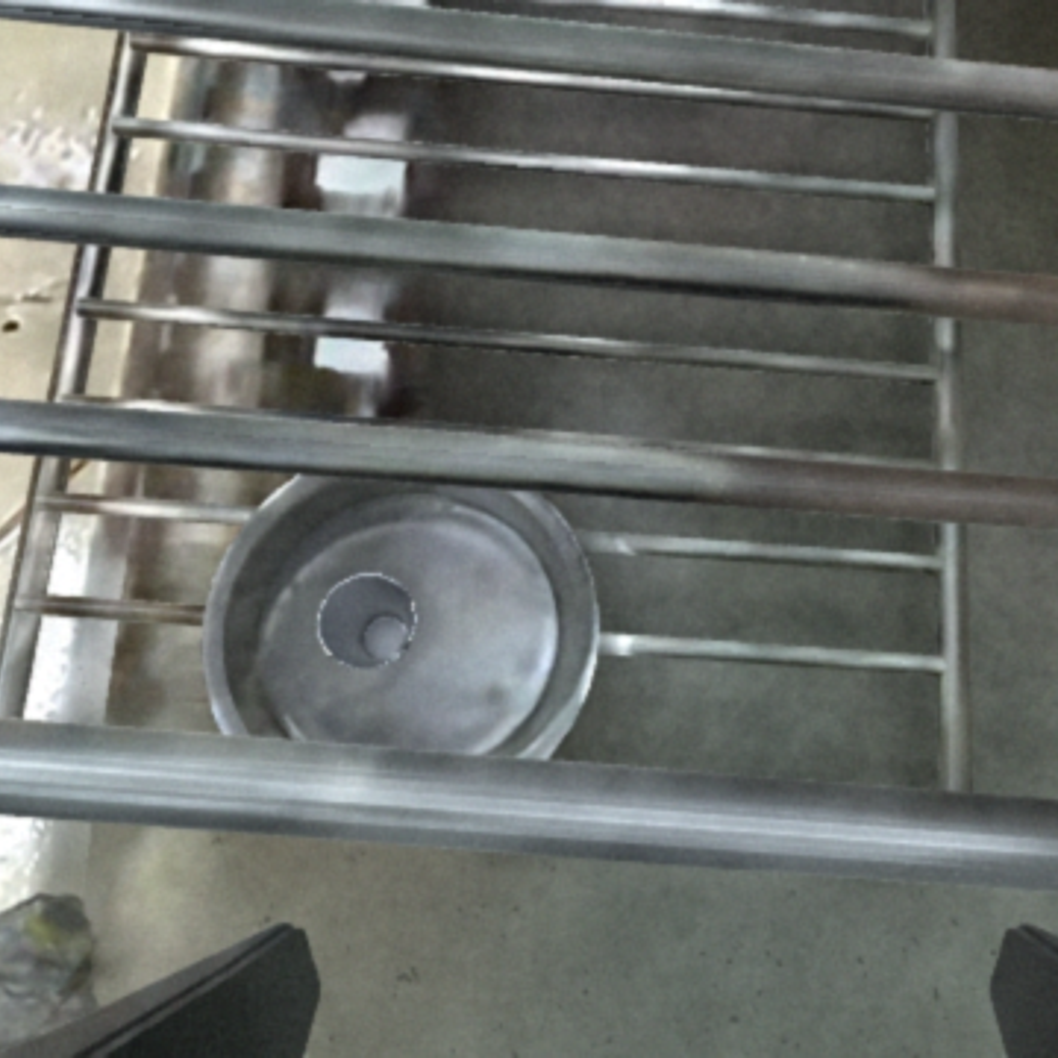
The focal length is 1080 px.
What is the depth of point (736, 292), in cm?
35.8
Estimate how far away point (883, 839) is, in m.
0.30
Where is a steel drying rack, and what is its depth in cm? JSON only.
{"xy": [277, 789], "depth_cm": 29.3}
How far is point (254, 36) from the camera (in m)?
0.37
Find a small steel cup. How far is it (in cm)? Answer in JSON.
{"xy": [354, 621], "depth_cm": 74.4}
